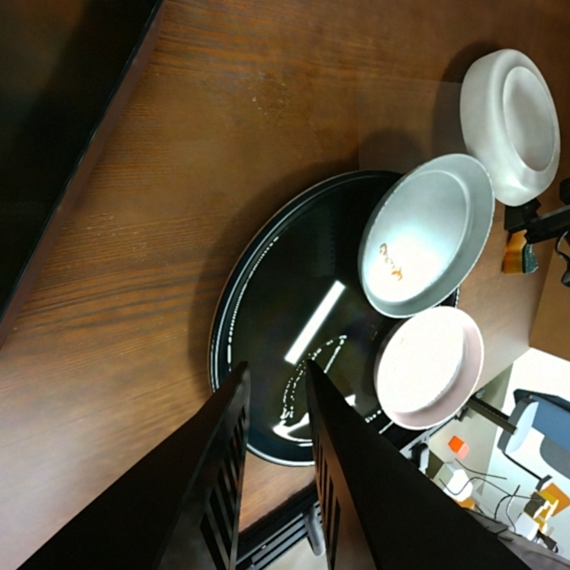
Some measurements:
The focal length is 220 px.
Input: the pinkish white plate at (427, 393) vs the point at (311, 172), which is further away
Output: The pinkish white plate at (427, 393).
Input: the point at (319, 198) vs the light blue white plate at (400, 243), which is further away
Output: The light blue white plate at (400, 243).
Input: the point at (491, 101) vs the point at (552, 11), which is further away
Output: The point at (552, 11).
